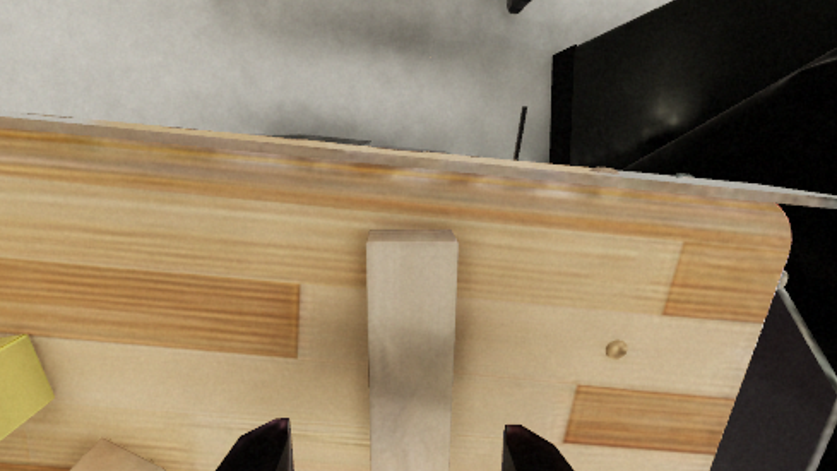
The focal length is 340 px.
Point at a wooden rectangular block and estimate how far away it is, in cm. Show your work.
Position in the image: (420, 408)
Edges: (368, 351), (453, 351)
Span in pixels = 453 − 368 = 85 px
Physical span ≈ 2.9 cm
Distance from the camera = focal length × physical span / span in pixels = 340 × 2.9 / 85 = 11.6 cm
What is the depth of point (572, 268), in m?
0.123
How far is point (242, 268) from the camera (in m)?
0.123
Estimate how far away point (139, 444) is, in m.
0.140
